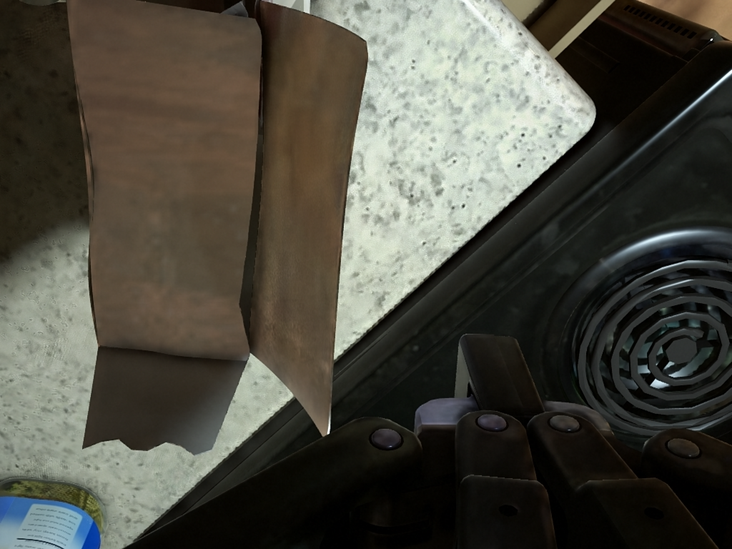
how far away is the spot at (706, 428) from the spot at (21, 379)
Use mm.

530 mm

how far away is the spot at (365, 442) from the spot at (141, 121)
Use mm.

142 mm

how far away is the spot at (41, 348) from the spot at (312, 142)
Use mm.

446 mm

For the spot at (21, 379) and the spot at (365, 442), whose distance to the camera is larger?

the spot at (21, 379)

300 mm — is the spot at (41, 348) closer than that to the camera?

nope

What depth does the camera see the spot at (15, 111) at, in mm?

480 mm

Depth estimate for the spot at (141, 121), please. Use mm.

218 mm

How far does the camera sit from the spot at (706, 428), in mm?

543 mm

